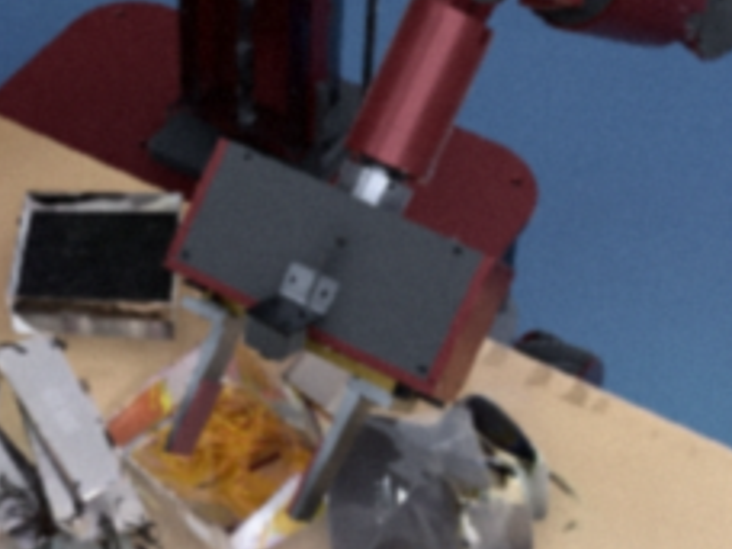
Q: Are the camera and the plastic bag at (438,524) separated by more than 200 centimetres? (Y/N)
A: N
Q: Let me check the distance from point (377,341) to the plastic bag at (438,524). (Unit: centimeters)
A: 13.8 centimetres
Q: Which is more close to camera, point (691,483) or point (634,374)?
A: point (691,483)
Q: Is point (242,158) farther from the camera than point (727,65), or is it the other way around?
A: point (727,65)
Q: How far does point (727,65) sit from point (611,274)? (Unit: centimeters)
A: 42.6 centimetres
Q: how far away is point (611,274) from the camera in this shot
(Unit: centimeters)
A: 224.8 centimetres
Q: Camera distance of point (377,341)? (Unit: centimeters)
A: 92.9 centimetres
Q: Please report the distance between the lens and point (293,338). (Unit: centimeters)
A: 92.0 centimetres
